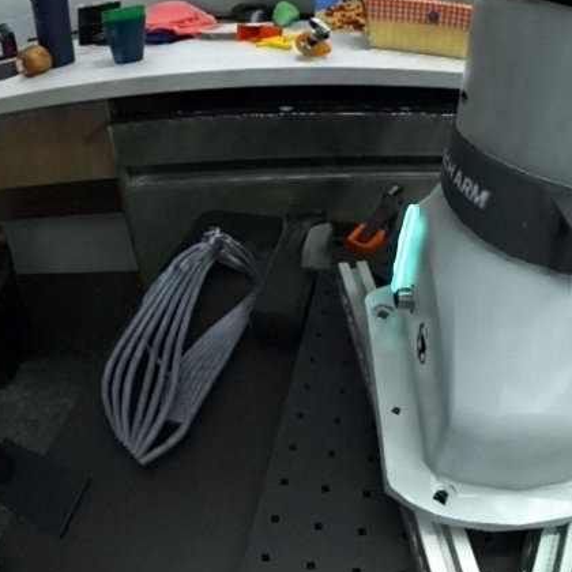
Of the tied grey cable at x=200, y=373 and the waste bin at x=2, y=331, which one is farther from the camera?
(A) the tied grey cable
(B) the waste bin
B
Depth-wise, how much farther is the red checkered basket at x=388, y=32 than the dark elongated block at x=296, y=252?
(A) 26cm
(B) 182cm
(C) 95cm
(D) 50cm
A
In terms of distance to the camera, which is greater: point x=437, y=471 or point x=411, y=341?
(A) point x=411, y=341
(B) point x=437, y=471
A
